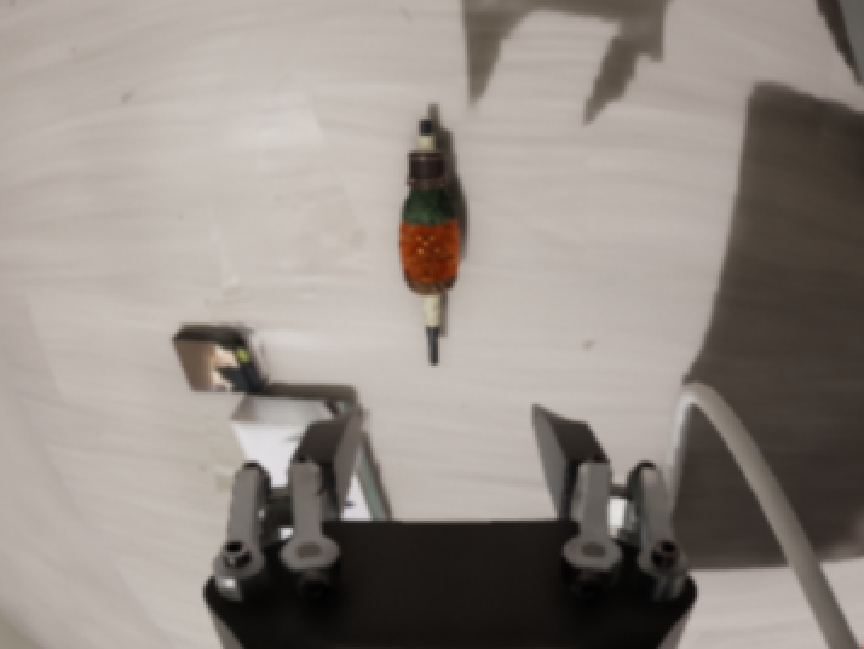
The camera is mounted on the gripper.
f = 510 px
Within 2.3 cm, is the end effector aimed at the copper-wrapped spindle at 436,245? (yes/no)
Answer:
no
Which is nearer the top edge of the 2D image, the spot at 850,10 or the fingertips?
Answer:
The spot at 850,10 is closer to the top edge than the fingertips.
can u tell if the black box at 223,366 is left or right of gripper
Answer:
It's left for the black box at 223,366.
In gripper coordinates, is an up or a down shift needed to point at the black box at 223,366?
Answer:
It's down.
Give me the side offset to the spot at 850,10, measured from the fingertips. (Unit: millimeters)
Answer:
193 mm right.
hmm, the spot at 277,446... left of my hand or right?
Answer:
Left, I think.
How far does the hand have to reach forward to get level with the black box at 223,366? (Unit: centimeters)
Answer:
Looks like 19.1 cm.
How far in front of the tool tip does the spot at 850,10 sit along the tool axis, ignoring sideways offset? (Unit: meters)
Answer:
Around 0.009 m forward.
